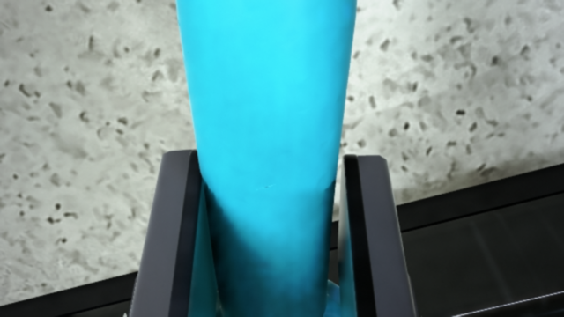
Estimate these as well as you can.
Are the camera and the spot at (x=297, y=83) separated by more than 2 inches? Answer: yes
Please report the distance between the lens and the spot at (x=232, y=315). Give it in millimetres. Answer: 92 millimetres
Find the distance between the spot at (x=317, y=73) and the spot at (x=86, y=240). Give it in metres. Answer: 0.152 metres
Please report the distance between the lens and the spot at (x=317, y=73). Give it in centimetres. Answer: 6.9 centimetres
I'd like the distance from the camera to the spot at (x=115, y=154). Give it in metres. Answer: 0.184 metres
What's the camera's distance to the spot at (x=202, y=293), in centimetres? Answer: 7.6 centimetres
